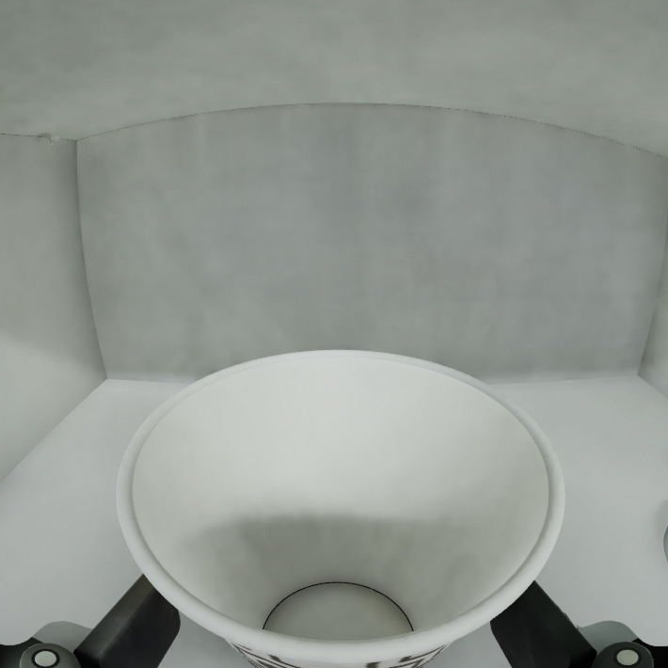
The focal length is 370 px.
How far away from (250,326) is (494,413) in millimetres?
247

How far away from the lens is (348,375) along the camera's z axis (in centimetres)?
11.2

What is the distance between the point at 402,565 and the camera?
0.12m

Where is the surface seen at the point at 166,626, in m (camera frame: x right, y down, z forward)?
(-0.043, 0.075, 0.067)

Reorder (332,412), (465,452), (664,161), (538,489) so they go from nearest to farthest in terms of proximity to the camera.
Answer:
(538,489) < (465,452) < (332,412) < (664,161)

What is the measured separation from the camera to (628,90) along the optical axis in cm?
12.1

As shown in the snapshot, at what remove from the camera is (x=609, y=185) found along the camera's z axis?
24.9 cm

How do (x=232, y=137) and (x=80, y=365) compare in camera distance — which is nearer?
(x=232, y=137)

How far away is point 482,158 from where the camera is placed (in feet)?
0.82

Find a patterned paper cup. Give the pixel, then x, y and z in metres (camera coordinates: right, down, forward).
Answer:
(283,529), at (-0.018, 0.071, 0.122)

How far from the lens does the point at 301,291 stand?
293mm

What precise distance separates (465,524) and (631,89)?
0.22 meters

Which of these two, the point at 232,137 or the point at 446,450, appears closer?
the point at 446,450

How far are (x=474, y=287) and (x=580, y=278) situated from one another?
0.354 ft

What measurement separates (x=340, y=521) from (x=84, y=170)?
33.6 centimetres

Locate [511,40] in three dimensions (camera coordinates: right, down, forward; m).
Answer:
(0.073, -0.121, 0.108)

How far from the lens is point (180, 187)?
26.4 cm

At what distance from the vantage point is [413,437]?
10.9 centimetres
